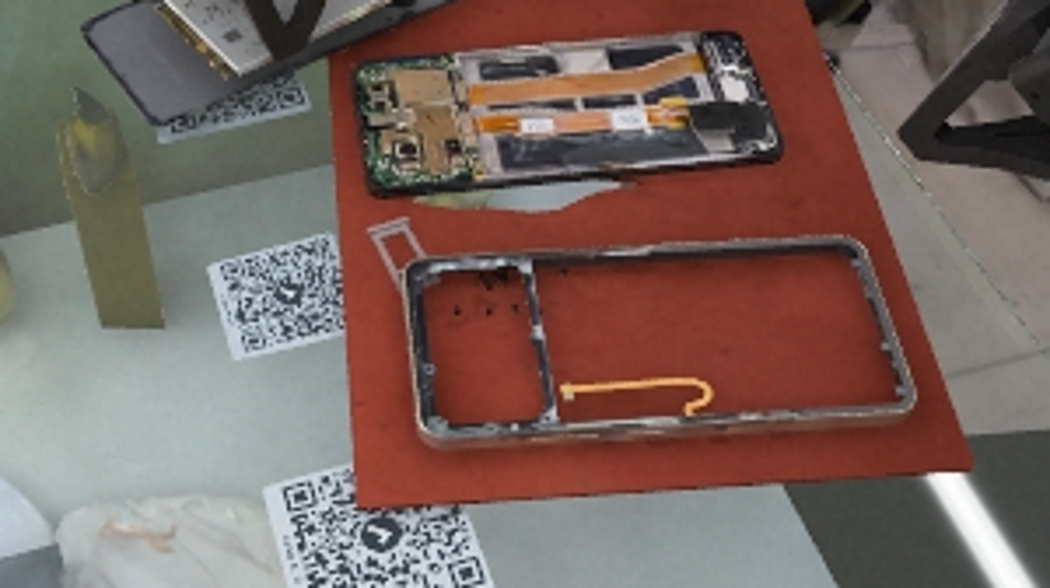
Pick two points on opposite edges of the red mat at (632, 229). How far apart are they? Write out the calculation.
Actual size: about 20.3 cm
Endpoints: (340, 248), (881, 213)
Size in the image = sqrt((881 - 340)^2 + (248 - 213)^2) = 542 px
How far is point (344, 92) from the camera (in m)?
0.56
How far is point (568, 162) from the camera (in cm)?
53.2
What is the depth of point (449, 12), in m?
0.59
